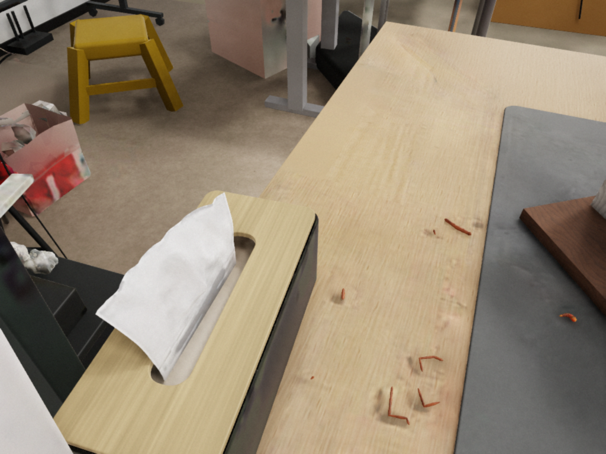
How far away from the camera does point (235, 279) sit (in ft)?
1.252

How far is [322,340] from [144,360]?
160 mm

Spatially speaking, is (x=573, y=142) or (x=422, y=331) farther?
(x=573, y=142)

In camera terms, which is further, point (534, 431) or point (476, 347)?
point (476, 347)

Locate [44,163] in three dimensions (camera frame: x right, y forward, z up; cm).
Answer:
(-85.4, 156.7, 21.0)

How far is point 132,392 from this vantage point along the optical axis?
28.3 centimetres

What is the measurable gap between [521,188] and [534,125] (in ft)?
0.517

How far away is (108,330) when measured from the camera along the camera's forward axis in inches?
46.27

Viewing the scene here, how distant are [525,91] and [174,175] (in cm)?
131.4

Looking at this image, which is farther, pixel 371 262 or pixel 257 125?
pixel 257 125

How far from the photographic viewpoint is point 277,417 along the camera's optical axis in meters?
0.358

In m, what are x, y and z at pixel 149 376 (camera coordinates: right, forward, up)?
(-0.094, 0.291, -0.091)

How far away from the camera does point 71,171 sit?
1.675m

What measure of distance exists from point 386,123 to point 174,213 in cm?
110.1

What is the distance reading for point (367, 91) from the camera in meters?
0.730

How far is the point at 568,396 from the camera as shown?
14.61 inches

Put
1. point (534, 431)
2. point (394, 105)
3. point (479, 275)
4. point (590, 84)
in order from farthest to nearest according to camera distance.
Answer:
point (590, 84) > point (394, 105) > point (479, 275) > point (534, 431)

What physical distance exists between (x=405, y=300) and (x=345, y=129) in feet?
0.966

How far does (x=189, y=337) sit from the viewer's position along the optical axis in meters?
0.334

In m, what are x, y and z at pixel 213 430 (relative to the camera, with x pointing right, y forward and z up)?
(-0.050, 0.266, -0.114)

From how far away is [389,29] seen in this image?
91.3cm

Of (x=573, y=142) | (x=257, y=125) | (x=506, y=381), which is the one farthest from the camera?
(x=257, y=125)

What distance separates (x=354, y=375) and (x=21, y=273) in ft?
0.959
